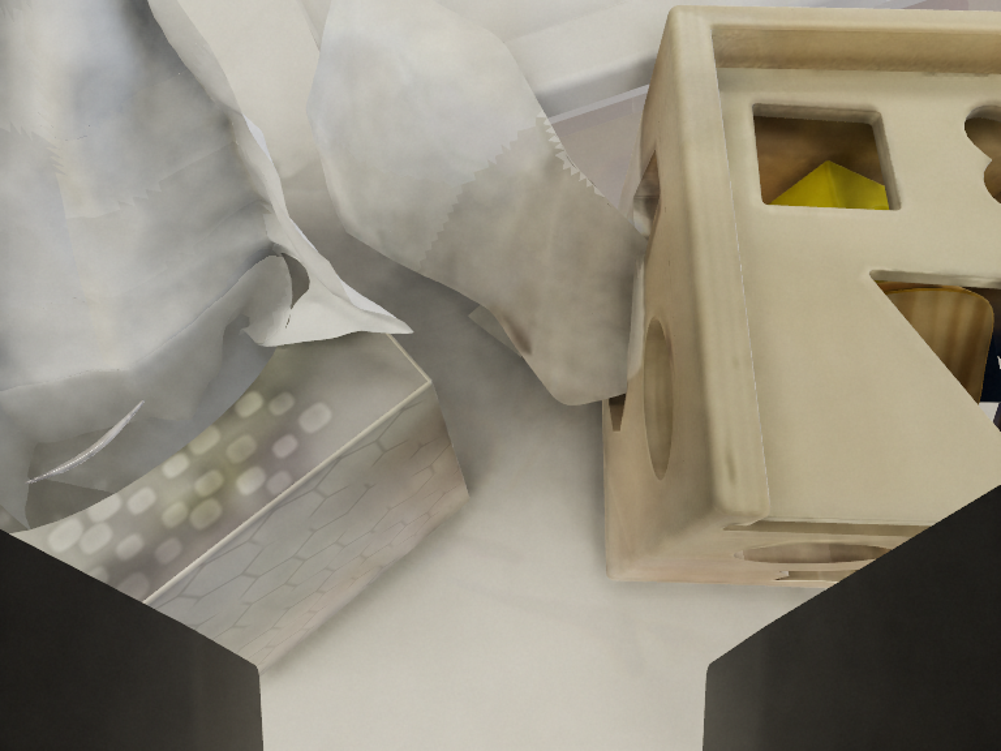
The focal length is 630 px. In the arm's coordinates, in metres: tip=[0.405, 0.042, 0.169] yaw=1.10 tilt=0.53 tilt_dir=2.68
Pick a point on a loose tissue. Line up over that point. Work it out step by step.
Loose tissue: at (443, 120)
Going straight down, the gripper lands at: (499, 658)
Gap right in the image ≈ -0.014 m
Gap up in the image ≈ 0.141 m
Image right, in the arm's axes = (cos(yaw), sin(yaw)) = (cos(1.10), sin(1.10)) = (0.454, 0.891)
Image up, in the arm's axes = (-sin(yaw), cos(yaw)) = (-0.891, 0.454)
Move = gap right · image right + gap up · image up = -0.014 · (0.454, 0.891) + 0.141 · (-0.891, 0.454) = (-0.132, 0.052) m
Goal = tip + move = (0.405, 0.042) + (-0.132, 0.052) = (0.273, 0.094) m
Length of the move = √((-0.132)² + 0.052²) = 0.142 m
Lined up already (within 0.02 m)? 0.142 ≥ 0.02, so no
